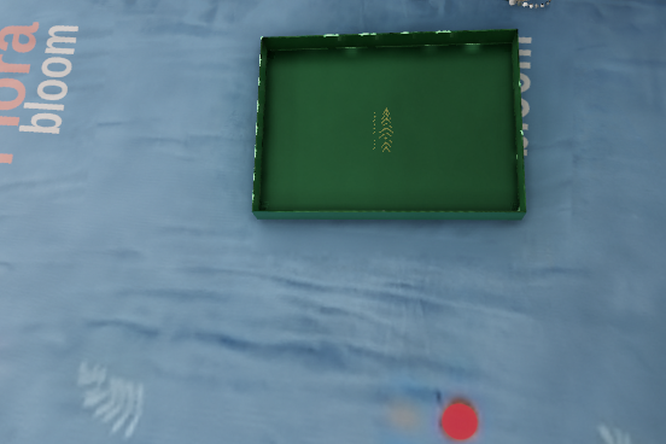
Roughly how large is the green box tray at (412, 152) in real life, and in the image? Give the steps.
Actual size ≈ 31.4 cm
Opposite edges: (256, 124), (522, 124)
Size in pixels = 522 - 256 = 266 px
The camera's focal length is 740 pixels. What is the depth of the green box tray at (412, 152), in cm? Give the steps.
Distance = focal length × actual size / size in pixels = 740 × 31.4 / 266 = 87.4 cm
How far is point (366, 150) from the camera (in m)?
0.872
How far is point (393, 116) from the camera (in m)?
0.878
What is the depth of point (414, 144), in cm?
86.5
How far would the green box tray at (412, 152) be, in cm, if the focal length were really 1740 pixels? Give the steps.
Distance = focal length × actual size / size in pixels = 1740 × 31.4 / 266 = 205.4 cm
